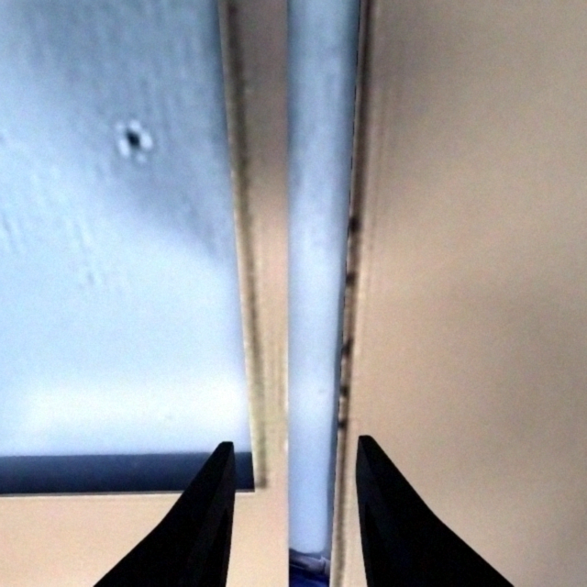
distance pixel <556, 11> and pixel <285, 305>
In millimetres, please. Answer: approx. 106 mm
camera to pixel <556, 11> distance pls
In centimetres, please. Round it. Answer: approx. 11 cm
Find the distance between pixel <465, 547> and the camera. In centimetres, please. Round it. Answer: approx. 7 cm
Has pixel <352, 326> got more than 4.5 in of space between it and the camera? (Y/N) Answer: Y
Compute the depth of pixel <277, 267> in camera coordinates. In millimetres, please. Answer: approx. 138 mm
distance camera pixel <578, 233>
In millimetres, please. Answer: approx. 134 mm
